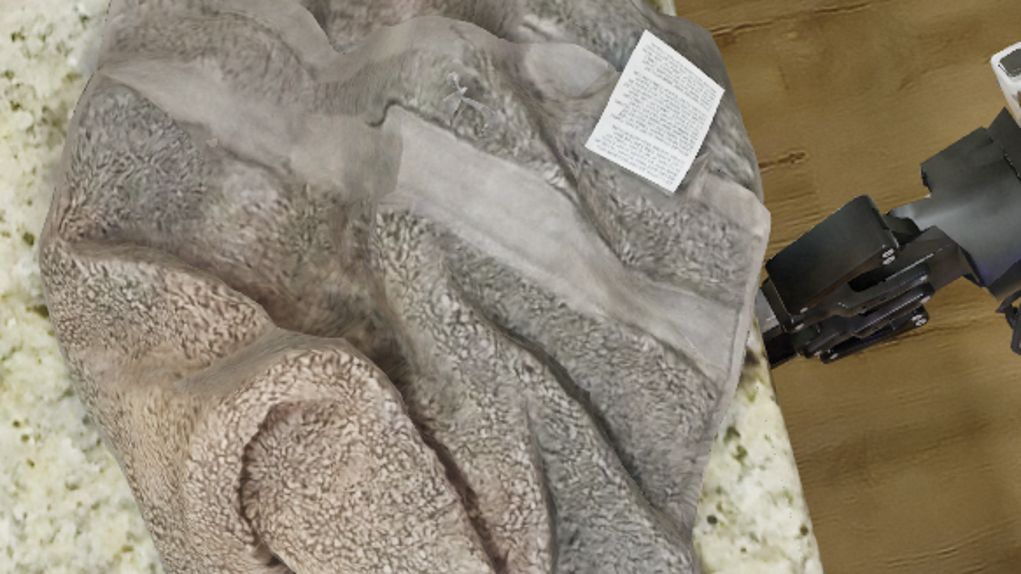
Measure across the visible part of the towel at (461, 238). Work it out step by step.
Real span ≈ 30.8 cm
Edges: (40, 238), (768, 238)
Span in pixels = 768 - 40 = 728 px
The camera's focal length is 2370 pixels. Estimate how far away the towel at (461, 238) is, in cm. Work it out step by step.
Depth = focal length × real span / span in pixels = 2370 × 30.8 / 728 = 100.3 cm
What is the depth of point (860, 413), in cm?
188.0
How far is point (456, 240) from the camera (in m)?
0.956
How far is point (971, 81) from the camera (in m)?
1.991
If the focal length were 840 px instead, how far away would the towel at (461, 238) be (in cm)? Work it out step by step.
Depth = focal length × real span / span in pixels = 840 × 30.8 / 728 = 35.5 cm
